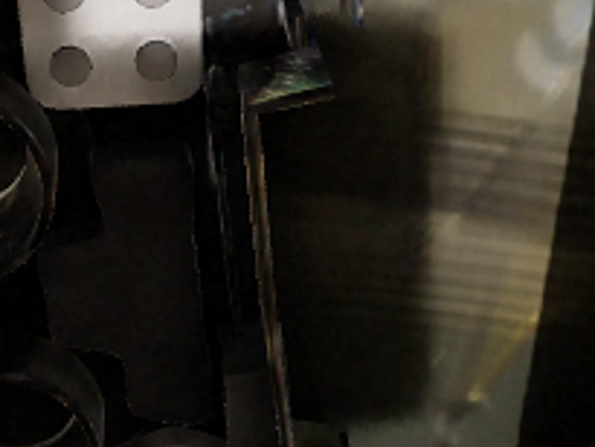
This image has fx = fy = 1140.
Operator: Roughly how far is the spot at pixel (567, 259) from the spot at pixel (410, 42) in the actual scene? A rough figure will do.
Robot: roughly 4 centimeters
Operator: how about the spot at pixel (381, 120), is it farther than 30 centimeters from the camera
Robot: no
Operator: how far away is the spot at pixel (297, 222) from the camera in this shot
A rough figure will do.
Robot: The spot at pixel (297, 222) sits about 17 centimeters away.
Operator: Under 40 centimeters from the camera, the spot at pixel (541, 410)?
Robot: yes
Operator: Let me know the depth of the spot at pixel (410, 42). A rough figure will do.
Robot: 16 centimeters or so.
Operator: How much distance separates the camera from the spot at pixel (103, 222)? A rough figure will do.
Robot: I'd say 16 centimeters.
